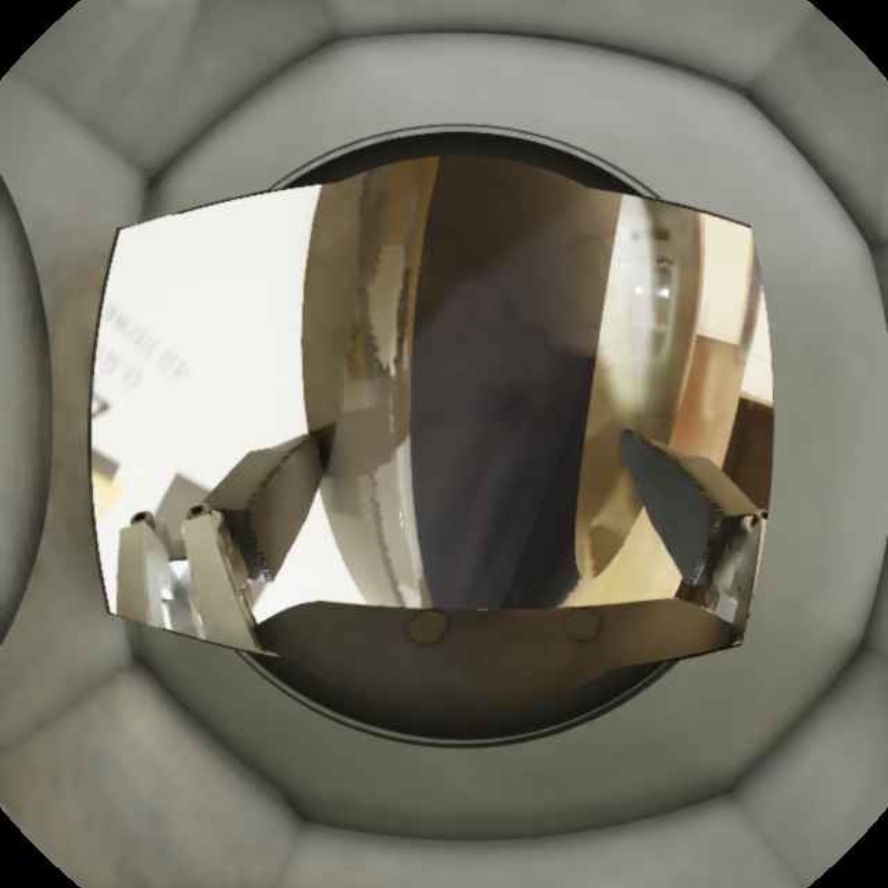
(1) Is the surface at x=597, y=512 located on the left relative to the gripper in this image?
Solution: No
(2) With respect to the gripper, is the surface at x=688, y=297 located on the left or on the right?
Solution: right
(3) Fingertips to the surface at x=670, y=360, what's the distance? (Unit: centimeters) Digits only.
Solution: 38.1
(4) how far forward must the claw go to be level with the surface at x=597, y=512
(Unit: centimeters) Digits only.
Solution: 16.1
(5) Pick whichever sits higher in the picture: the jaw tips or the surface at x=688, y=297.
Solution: The surface at x=688, y=297
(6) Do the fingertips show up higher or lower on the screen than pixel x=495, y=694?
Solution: Higher
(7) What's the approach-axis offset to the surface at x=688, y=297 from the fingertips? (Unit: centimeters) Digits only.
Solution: 29.2
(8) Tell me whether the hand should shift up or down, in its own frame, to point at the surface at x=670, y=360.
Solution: down
